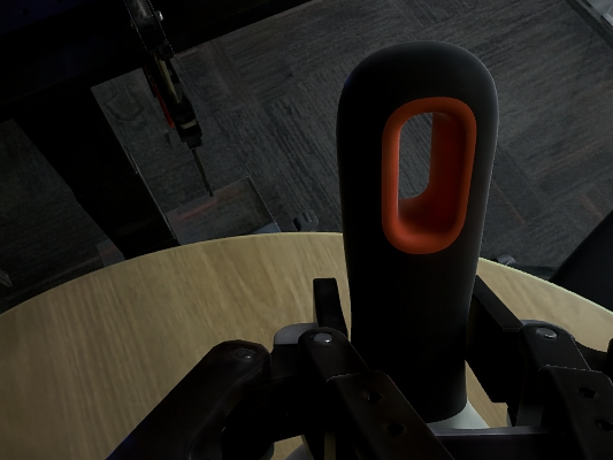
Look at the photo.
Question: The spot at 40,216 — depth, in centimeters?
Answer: 122.1 cm

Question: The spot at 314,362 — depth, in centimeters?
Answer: 11.3 cm

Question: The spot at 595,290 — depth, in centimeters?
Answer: 72.1 cm

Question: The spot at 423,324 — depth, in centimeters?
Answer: 13.8 cm

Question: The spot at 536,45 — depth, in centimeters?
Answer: 146.6 cm

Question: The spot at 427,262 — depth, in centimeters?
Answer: 13.1 cm

